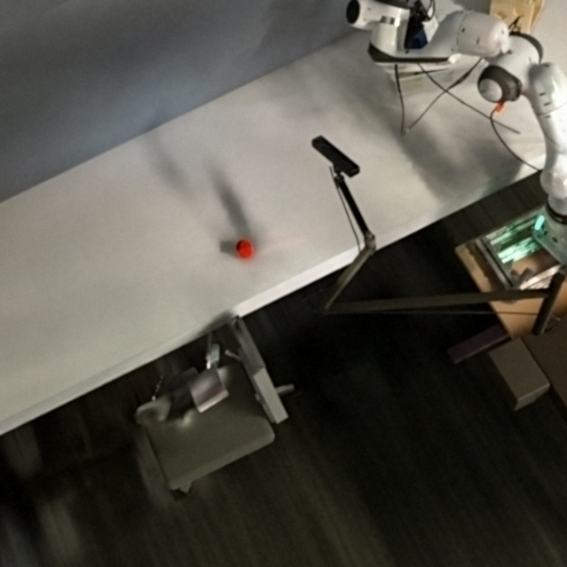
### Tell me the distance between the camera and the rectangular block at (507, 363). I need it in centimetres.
Approximately 237 cm

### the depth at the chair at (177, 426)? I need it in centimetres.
Approximately 278 cm

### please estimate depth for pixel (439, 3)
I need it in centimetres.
Approximately 297 cm

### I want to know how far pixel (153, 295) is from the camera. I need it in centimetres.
Approximately 262 cm

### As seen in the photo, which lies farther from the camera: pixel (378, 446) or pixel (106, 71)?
Pixel (378, 446)

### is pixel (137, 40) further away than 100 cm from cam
Yes

